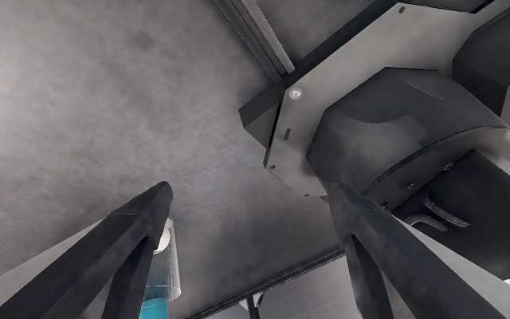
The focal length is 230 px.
The point at 119,74 sits 14.6 cm from the gripper's fingertips.
The gripper's remaining advance to be level with the point at 497,35 is 9.5 cm.
Distance from the fingertips to the point at 16,72: 19.0 cm.
The left/right displacement of the point at 497,35 relative to the tool tip is 16.8 cm right.
